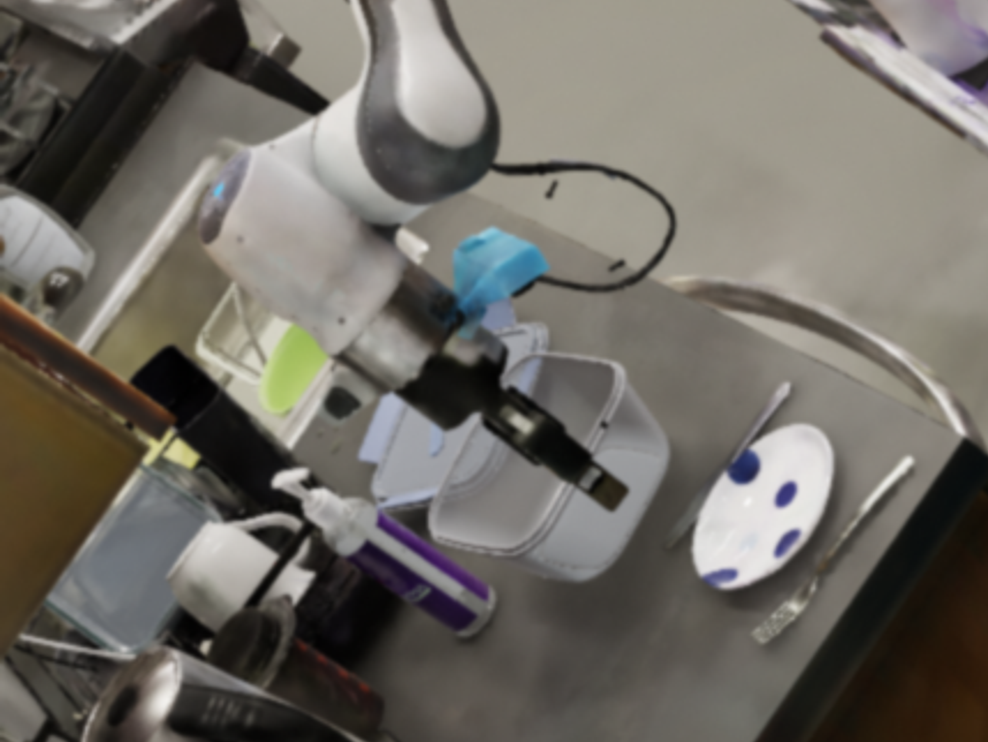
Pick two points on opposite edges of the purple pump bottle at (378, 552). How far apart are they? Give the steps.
Physical span ≈ 4.8 cm
Edge pixels: (364, 573), (398, 523)
Span in the image = √((398 − 364)² + (573 − 523)²) = 60 px
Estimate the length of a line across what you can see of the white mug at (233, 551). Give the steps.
Physical span ≈ 9.9 cm
Edge pixels: (189, 611), (260, 516)
Span in the image = √((260 − 189)² + (611 − 516)²) = 119 px
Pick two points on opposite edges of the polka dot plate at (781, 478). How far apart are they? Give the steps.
Physical span ≈ 13.8 cm
Edge pixels: (712, 585), (817, 428)
Span in the image = √((817 − 712)² + (585 − 428)²) = 189 px
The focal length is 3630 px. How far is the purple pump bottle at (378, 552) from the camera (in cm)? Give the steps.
Depth = focal length × physical span ÷ span in the image = 3630 × 4.8 ÷ 60 = 290.4 cm
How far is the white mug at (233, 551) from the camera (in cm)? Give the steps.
Depth = focal length × physical span ÷ span in the image = 3630 × 9.9 ÷ 119 = 302.0 cm
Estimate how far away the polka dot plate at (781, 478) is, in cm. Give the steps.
Depth = focal length × physical span ÷ span in the image = 3630 × 13.8 ÷ 189 = 265.0 cm
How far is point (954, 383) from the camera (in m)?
4.173
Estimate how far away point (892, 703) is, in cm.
262.8
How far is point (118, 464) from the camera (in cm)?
227.5
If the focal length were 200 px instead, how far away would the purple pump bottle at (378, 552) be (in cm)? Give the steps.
Depth = focal length × physical span ÷ span in the image = 200 × 4.8 ÷ 60 = 16.0 cm
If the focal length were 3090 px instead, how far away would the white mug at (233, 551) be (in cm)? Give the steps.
Depth = focal length × physical span ÷ span in the image = 3090 × 9.9 ÷ 119 = 257.1 cm
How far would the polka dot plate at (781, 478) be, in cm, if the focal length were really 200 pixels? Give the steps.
Depth = focal length × physical span ÷ span in the image = 200 × 13.8 ÷ 189 = 14.6 cm
